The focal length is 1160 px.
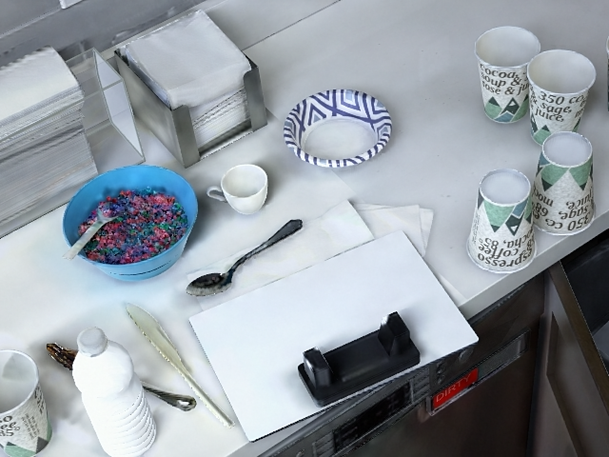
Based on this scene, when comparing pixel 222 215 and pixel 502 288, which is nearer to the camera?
pixel 502 288

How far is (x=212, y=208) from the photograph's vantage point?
1.574 meters

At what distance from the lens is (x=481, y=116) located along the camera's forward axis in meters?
1.644

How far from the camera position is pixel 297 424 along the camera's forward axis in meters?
1.370

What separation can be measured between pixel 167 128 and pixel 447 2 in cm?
51.6

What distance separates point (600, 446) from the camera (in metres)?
1.461

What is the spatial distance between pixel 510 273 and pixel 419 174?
8.17 inches

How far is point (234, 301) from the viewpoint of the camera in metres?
1.458

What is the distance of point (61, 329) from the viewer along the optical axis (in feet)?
4.794

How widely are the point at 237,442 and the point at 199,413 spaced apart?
0.203 ft

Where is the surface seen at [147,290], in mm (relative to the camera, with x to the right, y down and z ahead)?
(-201, 80, 1490)

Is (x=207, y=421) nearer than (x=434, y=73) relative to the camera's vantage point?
Yes

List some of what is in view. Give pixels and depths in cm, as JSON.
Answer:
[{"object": "small white cup", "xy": [247, 188], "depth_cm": 157.6}, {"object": "patterned paper bowl", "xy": [328, 136], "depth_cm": 164.4}, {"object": "blue bowl", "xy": [78, 204], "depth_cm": 152.7}, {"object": "square napkin", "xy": [201, 61], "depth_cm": 158.6}, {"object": "black holder", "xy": [329, 386], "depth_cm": 134.3}, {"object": "white paper", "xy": [344, 230], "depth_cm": 151.8}]

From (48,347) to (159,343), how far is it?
0.458ft

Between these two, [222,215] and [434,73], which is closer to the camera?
[222,215]

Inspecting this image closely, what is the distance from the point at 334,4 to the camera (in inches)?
72.54

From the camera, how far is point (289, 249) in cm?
151.0

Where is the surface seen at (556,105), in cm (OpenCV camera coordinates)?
(32.9, -16.1, 151.5)
